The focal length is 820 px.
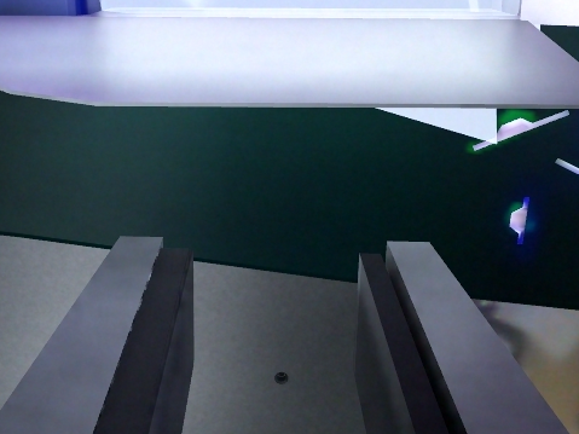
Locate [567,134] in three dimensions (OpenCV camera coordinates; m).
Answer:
(0.117, -0.035, 0.348)

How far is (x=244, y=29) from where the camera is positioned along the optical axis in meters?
0.099

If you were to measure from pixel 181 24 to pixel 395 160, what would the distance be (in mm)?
257

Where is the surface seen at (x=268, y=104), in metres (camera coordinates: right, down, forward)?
(-0.002, -0.010, 0.074)

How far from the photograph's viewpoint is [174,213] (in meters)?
0.356

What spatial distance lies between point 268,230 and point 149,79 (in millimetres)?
280

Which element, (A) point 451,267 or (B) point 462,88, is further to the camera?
(A) point 451,267

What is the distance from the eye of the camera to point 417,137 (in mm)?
347

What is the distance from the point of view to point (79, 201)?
0.354m

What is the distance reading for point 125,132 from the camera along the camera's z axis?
1.130 feet

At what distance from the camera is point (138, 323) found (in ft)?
0.200

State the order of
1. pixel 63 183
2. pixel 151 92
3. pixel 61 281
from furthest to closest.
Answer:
pixel 61 281 > pixel 63 183 > pixel 151 92

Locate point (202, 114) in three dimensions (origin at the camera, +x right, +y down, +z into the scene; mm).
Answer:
(-36, -43, 343)

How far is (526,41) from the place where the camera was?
0.312 feet

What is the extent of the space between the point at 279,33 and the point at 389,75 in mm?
20

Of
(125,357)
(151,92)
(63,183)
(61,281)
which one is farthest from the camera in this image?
(61,281)

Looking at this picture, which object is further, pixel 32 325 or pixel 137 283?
pixel 32 325

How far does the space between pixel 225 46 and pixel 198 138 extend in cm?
25.7

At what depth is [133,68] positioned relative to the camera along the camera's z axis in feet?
0.274

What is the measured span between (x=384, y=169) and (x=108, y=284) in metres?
0.291

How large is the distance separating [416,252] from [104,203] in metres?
0.292

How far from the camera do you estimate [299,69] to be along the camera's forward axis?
3.30 inches
